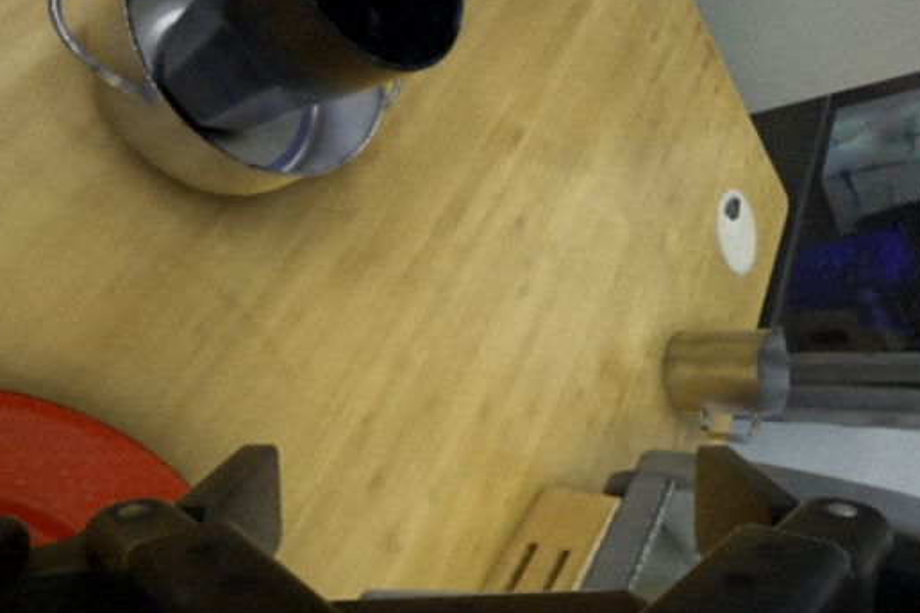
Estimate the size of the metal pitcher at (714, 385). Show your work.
Physical size ≈ 10.7 cm
Opposite edges: (664, 387), (789, 384)
Size in the image = √((789 − 664)² + (387 − 384)²) = 125 px
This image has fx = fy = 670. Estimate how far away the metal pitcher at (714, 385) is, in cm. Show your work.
Distance from the camera = focal length × physical size / size in the image = 670 × 10.7 / 125 = 57.4 cm
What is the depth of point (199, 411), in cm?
30.5
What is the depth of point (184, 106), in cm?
30.5
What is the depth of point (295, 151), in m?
0.35
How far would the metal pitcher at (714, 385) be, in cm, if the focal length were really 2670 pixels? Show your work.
Distance from the camera = focal length × physical size / size in the image = 2670 × 10.7 / 125 = 228.6 cm
